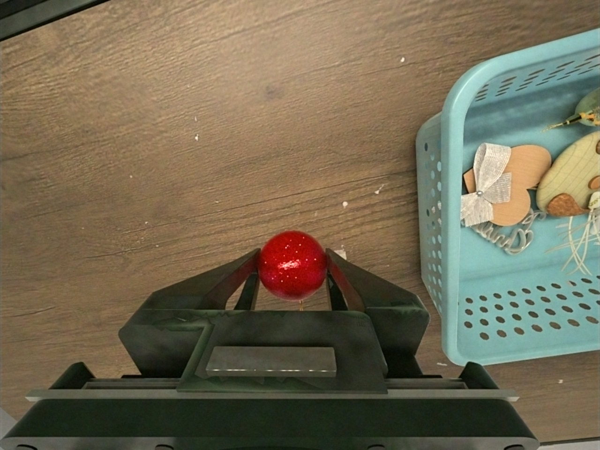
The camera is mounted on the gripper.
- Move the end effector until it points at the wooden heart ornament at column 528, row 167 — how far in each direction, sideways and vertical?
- 0.213 m to the right and 0.044 m up to line up with the wooden heart ornament at column 528, row 167.
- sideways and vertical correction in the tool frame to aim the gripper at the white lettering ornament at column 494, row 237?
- Aligning the claw with the white lettering ornament at column 494, row 237 in the tool frame takes 0.209 m to the right and 0.028 m down.
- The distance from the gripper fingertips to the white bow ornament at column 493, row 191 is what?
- It measures 0.198 m.
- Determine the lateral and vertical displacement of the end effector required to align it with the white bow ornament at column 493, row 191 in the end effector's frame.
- The alignment correction needed for the white bow ornament at column 493, row 191 in gripper coordinates is 0.184 m to the right and 0.023 m up.
